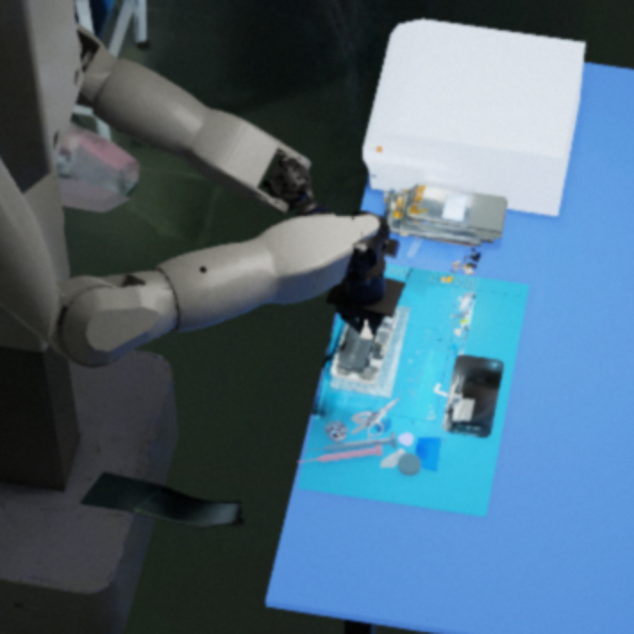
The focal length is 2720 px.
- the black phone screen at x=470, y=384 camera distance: 4.1 m
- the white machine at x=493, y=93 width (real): 0.3 m
